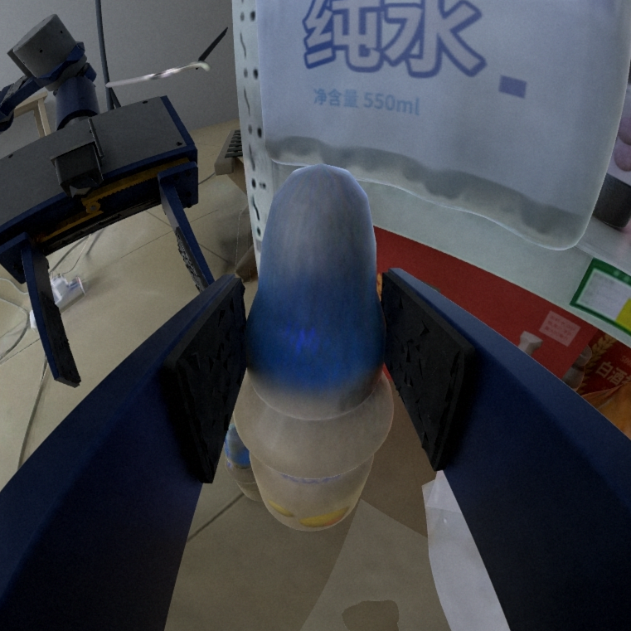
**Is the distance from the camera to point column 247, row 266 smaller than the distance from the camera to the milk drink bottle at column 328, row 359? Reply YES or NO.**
NO

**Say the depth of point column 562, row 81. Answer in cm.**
I'd say 8.1 cm.

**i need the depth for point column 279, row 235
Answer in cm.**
I'd say 6.0 cm.

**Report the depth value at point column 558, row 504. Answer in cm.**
About 2.0 cm from the camera.

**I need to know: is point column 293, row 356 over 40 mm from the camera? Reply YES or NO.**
YES

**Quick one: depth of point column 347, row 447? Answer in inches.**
About 3.3 in from the camera.

